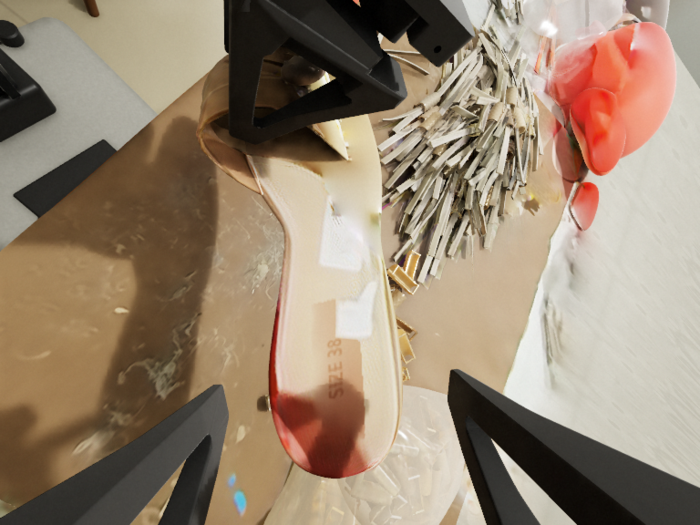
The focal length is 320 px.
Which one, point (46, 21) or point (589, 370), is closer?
point (589, 370)

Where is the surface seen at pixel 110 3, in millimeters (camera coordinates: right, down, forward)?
(-688, -746, 931)

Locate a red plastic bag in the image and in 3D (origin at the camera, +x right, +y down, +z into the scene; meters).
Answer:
(633, 74), at (0.426, -0.282, 0.485)

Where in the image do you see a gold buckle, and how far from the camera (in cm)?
(401,278), 34.0 cm

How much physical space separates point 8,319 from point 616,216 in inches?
30.85

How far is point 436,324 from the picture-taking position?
1.216ft

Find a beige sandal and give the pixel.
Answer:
(345, 435)

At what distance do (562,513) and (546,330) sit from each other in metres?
0.228

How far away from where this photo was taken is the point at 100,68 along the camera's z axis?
727 mm

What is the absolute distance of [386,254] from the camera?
0.357 metres

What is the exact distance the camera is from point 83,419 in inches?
9.11

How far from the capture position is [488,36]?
0.449m

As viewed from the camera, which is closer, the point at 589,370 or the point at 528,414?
the point at 528,414

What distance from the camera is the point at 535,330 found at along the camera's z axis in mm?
438

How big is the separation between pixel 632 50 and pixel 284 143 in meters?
0.617

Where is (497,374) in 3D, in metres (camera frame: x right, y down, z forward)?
(0.180, 0.136, 0.395)

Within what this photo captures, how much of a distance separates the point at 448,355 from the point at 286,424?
0.924ft

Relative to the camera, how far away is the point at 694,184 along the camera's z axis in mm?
707

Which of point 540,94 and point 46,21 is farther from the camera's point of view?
point 46,21

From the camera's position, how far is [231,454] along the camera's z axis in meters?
0.267
